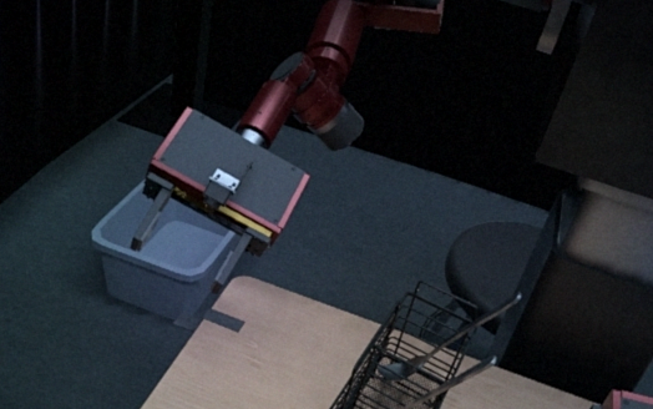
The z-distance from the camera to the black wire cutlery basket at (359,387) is 0.73 m.
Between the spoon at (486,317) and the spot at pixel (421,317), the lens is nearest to the spoon at (486,317).
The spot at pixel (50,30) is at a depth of 1.72 m.
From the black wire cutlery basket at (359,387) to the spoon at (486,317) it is 0.14 m.
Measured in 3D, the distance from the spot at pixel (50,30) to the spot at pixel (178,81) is 0.67 m.
